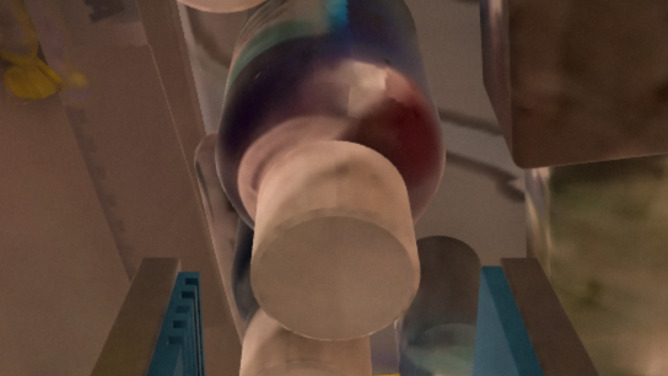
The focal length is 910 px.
Q: Find the distance between pixel (323,10) and the camera.
A: About 19.4 cm.
Q: Which sits in front relative to the camera, pixel (488,80) or pixel (597,135)?
A: Pixel (597,135).
Q: Of pixel (354,246) and pixel (593,325), which has the smaller depth?
A: Pixel (354,246).
Q: Determine the distance from pixel (593,325) to pixel (488,80).
A: About 6.9 cm.
